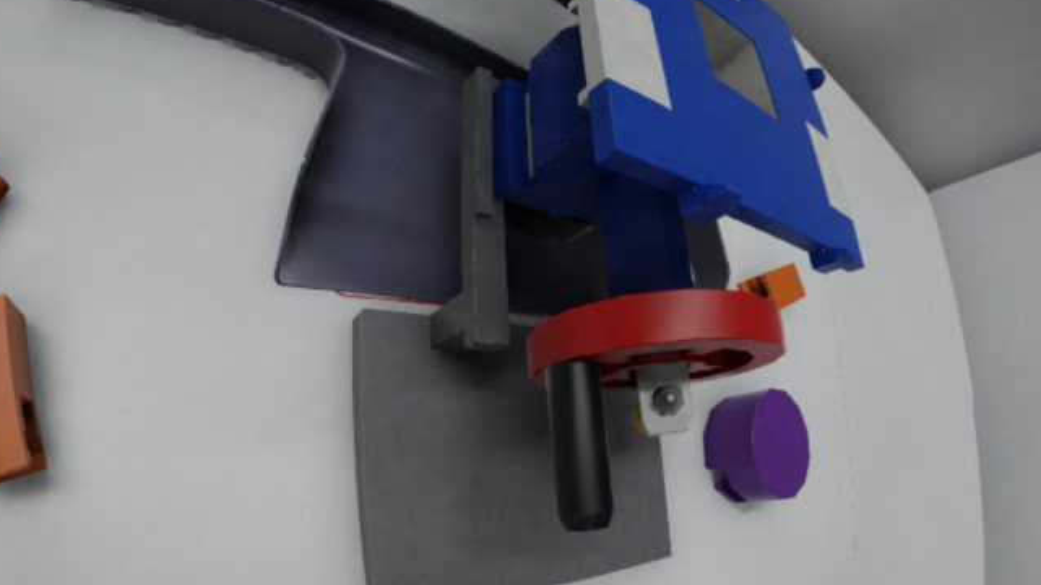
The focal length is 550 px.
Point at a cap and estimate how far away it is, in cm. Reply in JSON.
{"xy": [775, 462], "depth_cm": 26.4}
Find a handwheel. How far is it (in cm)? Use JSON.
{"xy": [582, 473], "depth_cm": 12.3}
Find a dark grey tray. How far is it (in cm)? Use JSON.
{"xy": [382, 54], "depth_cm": 19.3}
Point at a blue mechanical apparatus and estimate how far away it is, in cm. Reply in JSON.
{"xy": [630, 147], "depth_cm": 9.2}
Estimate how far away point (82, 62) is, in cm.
11.1
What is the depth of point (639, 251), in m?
0.148
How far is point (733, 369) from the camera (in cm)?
16.6
